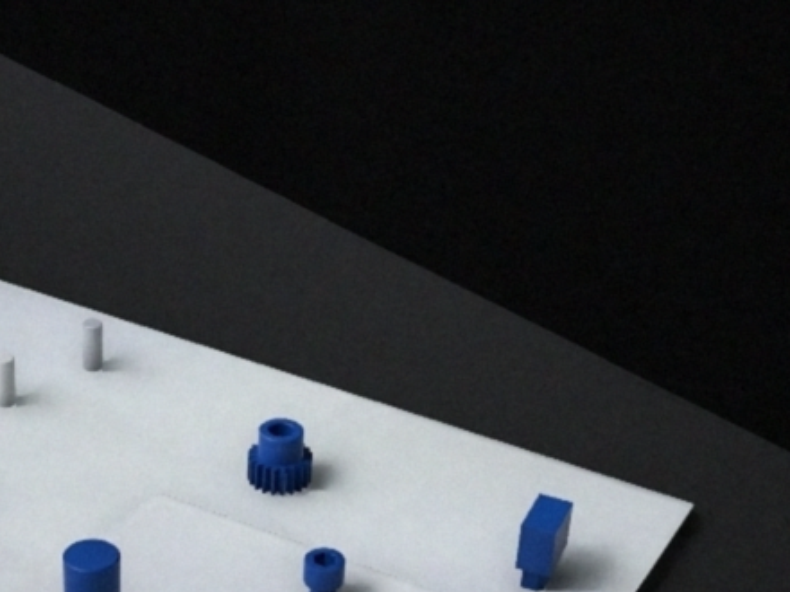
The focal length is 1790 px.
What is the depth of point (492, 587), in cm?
58.3
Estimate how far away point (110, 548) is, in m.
0.501
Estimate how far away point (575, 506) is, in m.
0.628
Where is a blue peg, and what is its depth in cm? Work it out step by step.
Position in the image: (544, 546)
Edge pixels: (532, 590), (551, 497)
Size in pixels = sqrt((551 - 532)^2 + (590 - 497)^2) = 95 px
Actual size: about 3.1 cm
Depth = focal length * actual size / size in pixels = 1790 * 3.1 / 95 = 58.4 cm
